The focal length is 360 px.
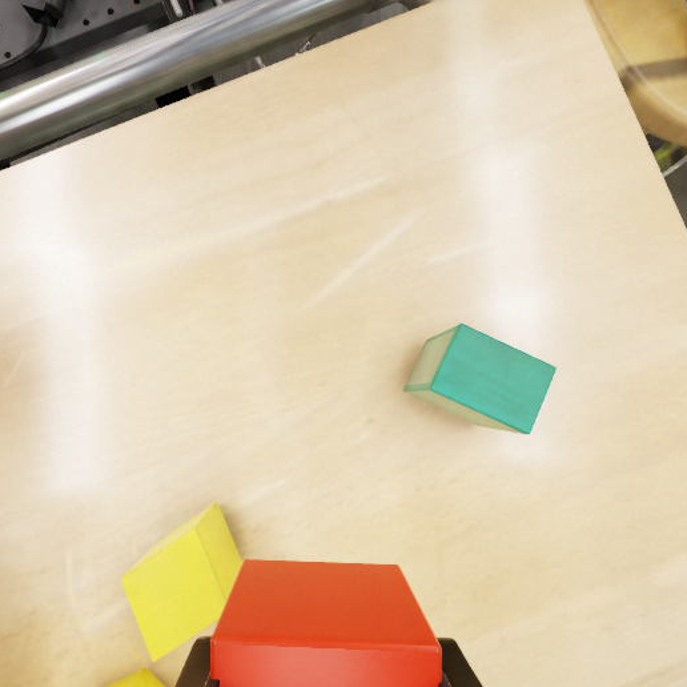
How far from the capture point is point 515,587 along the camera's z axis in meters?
0.16

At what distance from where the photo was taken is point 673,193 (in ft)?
4.11

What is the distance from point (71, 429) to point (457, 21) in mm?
269

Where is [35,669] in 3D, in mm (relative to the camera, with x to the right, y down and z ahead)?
(-141, 148, 131)

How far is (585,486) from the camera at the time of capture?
174 mm

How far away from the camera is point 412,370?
0.562 ft

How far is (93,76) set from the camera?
0.20m

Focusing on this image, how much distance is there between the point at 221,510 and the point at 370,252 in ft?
0.46

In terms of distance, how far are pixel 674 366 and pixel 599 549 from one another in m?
0.09

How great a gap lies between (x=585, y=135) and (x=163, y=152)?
0.664ft

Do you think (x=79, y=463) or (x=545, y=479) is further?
(x=545, y=479)

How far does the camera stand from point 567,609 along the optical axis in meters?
0.16

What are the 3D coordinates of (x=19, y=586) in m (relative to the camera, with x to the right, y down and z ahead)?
(-0.150, 0.112, 0.136)

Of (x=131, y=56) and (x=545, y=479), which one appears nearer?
(x=545, y=479)

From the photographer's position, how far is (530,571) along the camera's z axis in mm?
165

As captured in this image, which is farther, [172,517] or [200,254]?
[200,254]

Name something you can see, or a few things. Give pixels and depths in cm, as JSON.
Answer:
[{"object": "green block", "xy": [450, 365], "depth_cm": 13.5}, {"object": "yellow block", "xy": [203, 585], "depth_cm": 11.7}]

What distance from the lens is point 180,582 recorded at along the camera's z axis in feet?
0.38
